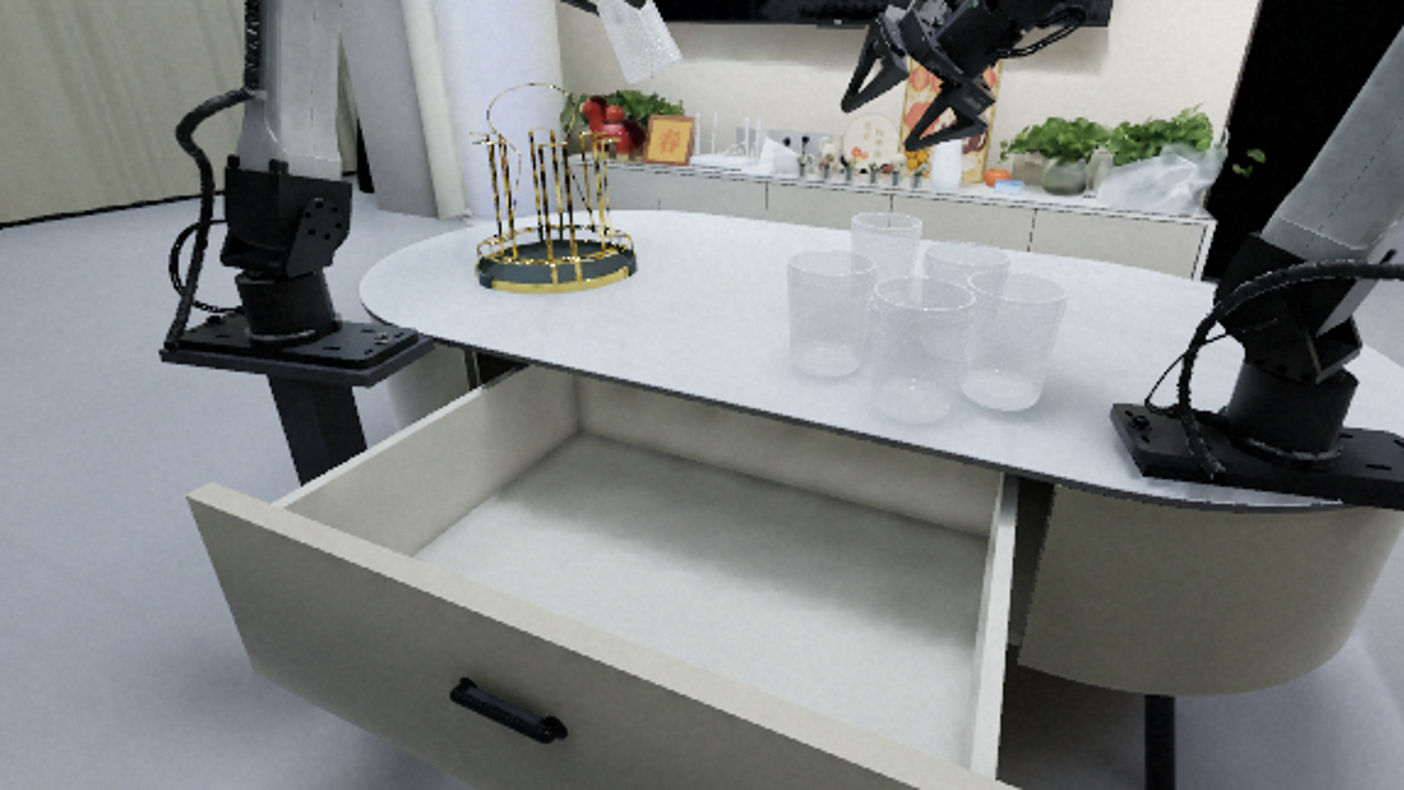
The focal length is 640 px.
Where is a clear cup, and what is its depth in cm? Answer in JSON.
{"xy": [1018, 350], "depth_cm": 50.2}
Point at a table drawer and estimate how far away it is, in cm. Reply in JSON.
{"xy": [771, 644], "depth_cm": 50.3}
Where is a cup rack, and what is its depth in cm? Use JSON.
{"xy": [532, 272], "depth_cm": 82.1}
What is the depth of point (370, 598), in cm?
38.8
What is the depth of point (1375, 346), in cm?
164.4
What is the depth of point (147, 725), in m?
0.65
